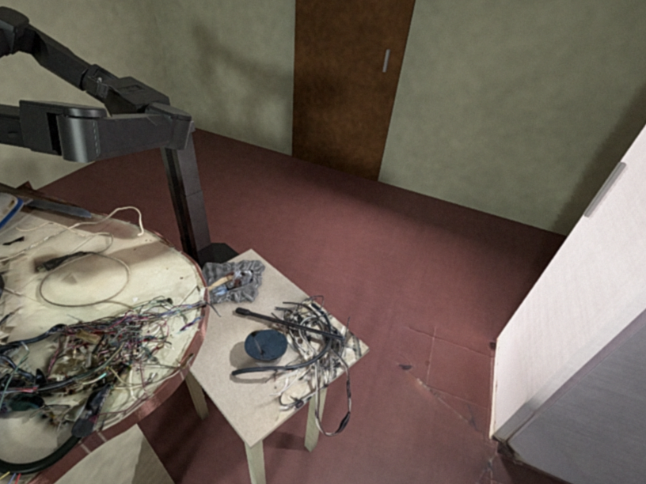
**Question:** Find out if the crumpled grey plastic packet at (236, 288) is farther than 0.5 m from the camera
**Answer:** yes

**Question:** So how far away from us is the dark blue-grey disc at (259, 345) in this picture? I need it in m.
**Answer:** around 0.96 m

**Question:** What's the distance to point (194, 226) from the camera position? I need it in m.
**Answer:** around 1.52 m

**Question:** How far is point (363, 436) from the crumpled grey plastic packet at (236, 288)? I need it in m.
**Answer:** around 1.00 m

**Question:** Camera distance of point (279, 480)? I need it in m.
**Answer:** around 1.48 m

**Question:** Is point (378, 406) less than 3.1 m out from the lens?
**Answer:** yes

